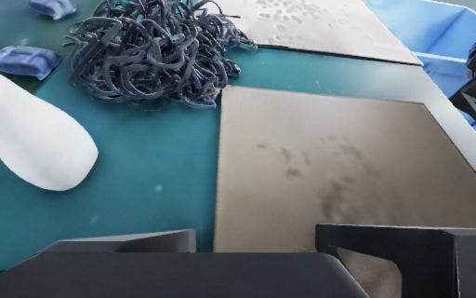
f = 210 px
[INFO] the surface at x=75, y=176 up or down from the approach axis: Up.
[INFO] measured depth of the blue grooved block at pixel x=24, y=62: 7.7 inches.
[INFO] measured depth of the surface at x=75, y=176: 5.1 inches.
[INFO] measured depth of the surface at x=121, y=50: 7.2 inches.
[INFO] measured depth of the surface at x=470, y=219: 6.0 inches.
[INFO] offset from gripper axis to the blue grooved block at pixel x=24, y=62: 8.4 inches to the left and 5.1 inches up.
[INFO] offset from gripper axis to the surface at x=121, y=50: 4.5 inches to the left and 5.4 inches up.
